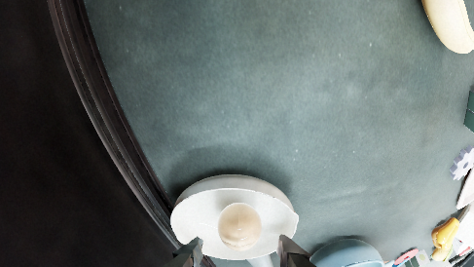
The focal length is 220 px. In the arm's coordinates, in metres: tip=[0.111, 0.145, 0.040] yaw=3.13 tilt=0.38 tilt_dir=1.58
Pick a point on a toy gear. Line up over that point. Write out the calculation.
Toy gear: at (462, 167)
Spot straight below the gripper: (240, 190)
Error right in the picture ≈ 0.294 m
Error up in the picture ≈ 0.017 m
Picture right, in the arm's axes = (cos(yaw), sin(yaw)) = (cos(3.13), sin(3.13)) = (-1.000, 0.012)
Picture up, in the arm's axes = (-sin(yaw), cos(yaw)) = (-0.012, -1.000)
Move = error right · picture right + error up · picture up = 0.294 · (-1.000, 0.012) + 0.017 · (-0.012, -1.000) = (-0.294, -0.013) m
New position = tip + move = (0.111, 0.145) + (-0.294, -0.013) = (-0.183, 0.132) m
Length of the move = √((-0.294)² + (-0.013)²) = 0.294 m
Lined up to begin with (within 0.02 m)? 0.294 ≥ 0.02, so no
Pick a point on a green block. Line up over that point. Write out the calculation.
Green block: at (469, 120)
Spot straight below the gripper: (240, 190)
Error right in the picture ≈ 0.253 m
Error up in the picture ≈ 0.086 m
Picture right, in the arm's axes = (cos(yaw), sin(yaw)) = (cos(3.13), sin(3.13)) = (-1.000, 0.012)
Picture up, in the arm's axes = (-sin(yaw), cos(yaw)) = (-0.012, -1.000)
Move = error right · picture right + error up · picture up = 0.253 · (-1.000, 0.012) + 0.086 · (-0.012, -1.000) = (-0.254, -0.083) m
New position = tip + move = (0.111, 0.145) + (-0.254, -0.083) = (-0.143, 0.062) m
Length of the move = √((-0.254)² + (-0.083)²) = 0.267 m
Lined up to begin with (within 0.02 m)? 0.267 ≥ 0.02, so no
